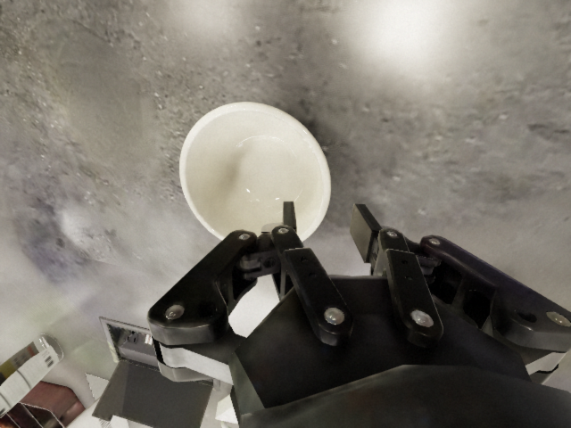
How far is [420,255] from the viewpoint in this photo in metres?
0.120

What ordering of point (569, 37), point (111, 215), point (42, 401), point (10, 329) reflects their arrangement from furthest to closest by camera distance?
point (42, 401), point (10, 329), point (111, 215), point (569, 37)

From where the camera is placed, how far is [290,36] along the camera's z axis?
21.5 cm

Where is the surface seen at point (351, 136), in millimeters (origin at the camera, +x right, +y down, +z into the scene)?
(63, -73, 240)

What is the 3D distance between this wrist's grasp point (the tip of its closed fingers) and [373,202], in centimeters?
11.4

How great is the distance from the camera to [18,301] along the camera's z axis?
0.494 metres

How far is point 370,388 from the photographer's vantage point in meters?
0.040

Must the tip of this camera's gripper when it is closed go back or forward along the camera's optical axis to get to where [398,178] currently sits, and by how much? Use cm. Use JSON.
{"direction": "forward", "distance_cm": 7.6}

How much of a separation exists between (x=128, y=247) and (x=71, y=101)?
19.2 centimetres

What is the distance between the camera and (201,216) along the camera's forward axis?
9.40 inches

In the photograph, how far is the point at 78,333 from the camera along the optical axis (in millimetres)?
499

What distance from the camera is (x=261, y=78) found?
234 mm

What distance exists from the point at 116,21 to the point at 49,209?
0.281 metres

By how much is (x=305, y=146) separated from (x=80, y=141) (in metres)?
0.272

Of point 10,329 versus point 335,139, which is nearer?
point 335,139

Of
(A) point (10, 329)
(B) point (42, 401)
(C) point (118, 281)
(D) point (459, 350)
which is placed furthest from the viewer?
(B) point (42, 401)

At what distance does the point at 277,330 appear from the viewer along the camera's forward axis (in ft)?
0.250

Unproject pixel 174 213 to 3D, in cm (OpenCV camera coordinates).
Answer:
(-14.0, -0.1, 32.3)

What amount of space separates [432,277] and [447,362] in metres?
0.062

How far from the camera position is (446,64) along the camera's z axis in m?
0.202

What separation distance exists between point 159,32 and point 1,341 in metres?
0.790

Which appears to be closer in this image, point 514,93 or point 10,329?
point 514,93

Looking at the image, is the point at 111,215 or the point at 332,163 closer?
the point at 332,163

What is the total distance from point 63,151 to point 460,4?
1.404 ft

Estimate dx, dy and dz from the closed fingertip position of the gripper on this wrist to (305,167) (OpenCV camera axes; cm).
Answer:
(-0.5, -4.6, 7.9)

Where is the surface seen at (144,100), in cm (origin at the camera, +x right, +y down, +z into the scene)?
(-14.7, -11.8, 26.6)

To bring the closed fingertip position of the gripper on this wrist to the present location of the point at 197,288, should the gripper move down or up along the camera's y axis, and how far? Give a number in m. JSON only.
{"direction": "down", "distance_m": 0.025}
